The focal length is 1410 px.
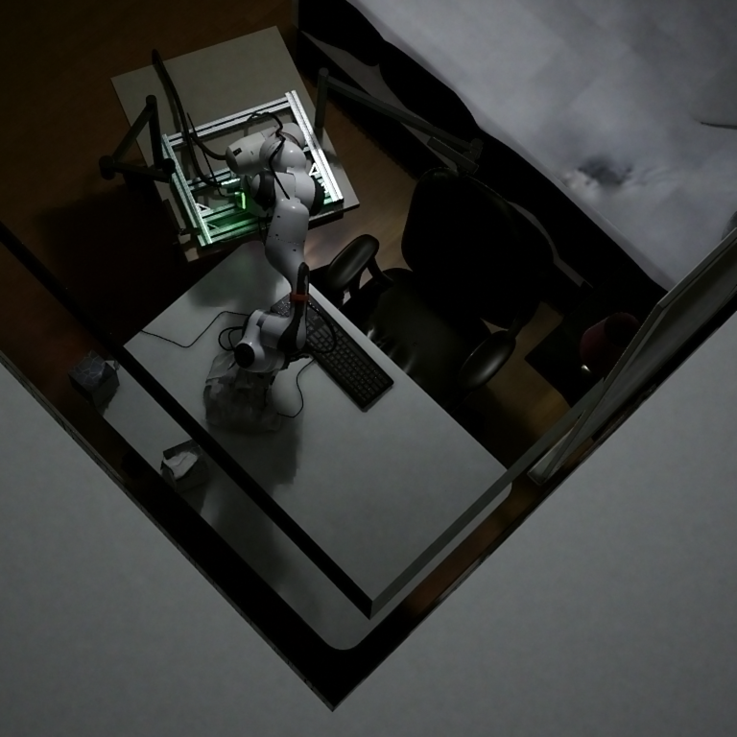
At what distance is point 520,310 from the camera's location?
15.418 ft

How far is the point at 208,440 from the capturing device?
3.397 m

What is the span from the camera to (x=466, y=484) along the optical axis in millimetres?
4422

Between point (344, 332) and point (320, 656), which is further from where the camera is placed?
point (320, 656)

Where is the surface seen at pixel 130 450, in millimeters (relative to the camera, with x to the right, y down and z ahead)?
(-862, 297, 5107)

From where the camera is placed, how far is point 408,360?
4841 millimetres

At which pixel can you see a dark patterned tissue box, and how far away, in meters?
(87, 380), 4.315 meters

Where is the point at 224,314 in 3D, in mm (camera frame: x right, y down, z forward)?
(-466, -175, 4561)

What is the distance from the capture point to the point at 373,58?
204.63 inches

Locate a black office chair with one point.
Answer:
(445, 303)

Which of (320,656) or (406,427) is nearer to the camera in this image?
(406,427)

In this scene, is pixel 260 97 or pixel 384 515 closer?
pixel 384 515

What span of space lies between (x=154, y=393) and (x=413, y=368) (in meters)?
1.526

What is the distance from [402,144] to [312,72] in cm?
50.8

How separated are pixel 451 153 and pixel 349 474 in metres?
1.040

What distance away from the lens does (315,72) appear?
5.652 meters

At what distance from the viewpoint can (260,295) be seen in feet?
15.076

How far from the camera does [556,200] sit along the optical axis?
4902 mm

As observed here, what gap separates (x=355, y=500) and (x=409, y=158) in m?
1.708
